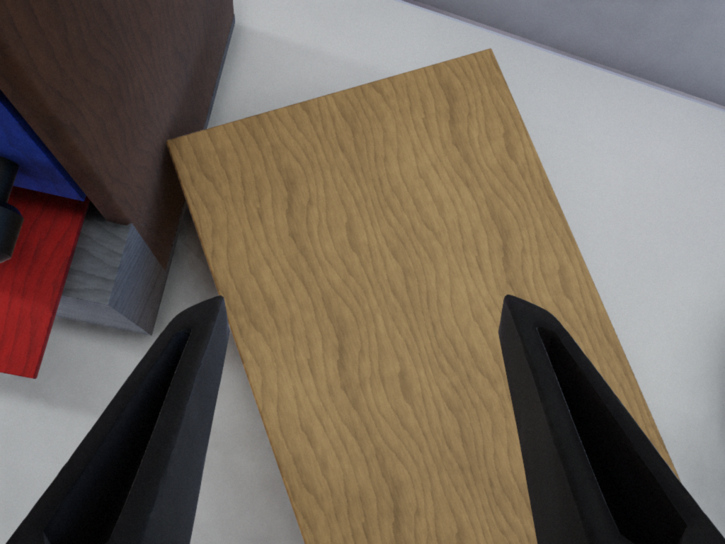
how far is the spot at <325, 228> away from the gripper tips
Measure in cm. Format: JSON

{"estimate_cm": 15}

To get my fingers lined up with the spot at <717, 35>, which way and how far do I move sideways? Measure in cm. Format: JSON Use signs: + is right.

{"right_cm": 19}

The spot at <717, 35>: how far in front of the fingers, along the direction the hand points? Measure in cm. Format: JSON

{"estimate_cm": 27}

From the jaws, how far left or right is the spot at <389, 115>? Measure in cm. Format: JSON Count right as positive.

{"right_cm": 1}

